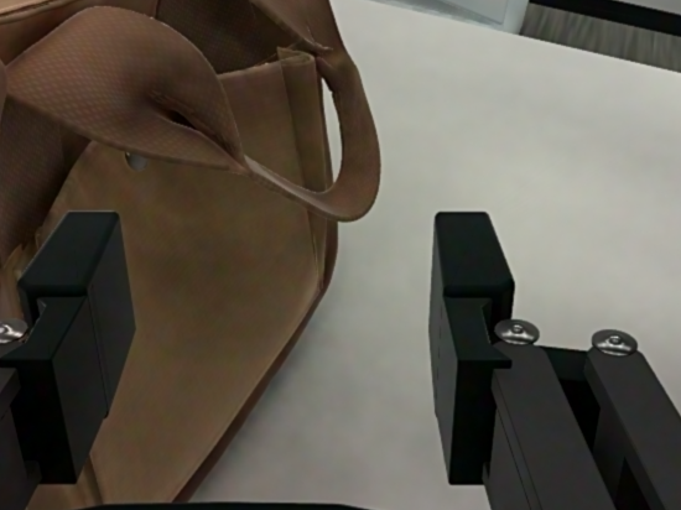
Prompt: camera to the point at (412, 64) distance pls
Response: About 676 millimetres.

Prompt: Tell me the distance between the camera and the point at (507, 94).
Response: About 655 millimetres.

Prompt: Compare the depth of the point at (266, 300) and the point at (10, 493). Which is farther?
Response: The point at (266, 300).

